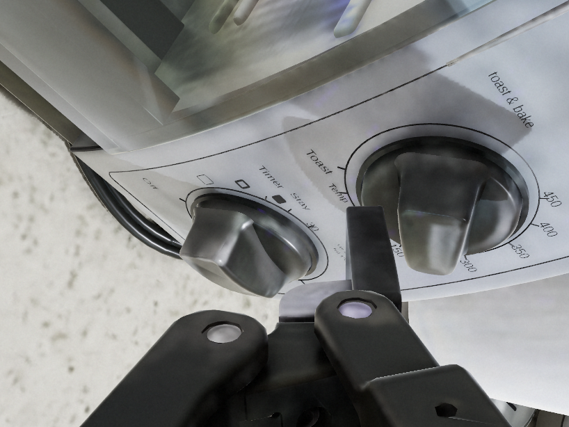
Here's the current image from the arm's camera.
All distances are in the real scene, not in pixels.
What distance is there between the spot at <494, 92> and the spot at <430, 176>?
Around 2.1 cm, point to point.
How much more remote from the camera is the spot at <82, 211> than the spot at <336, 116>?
Around 10.3 cm, I think.
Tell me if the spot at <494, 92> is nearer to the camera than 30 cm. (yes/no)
Yes.
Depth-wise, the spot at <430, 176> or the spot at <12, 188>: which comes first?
It looks like the spot at <430, 176> is nearer.
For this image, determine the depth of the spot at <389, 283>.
It's 13.4 cm away.
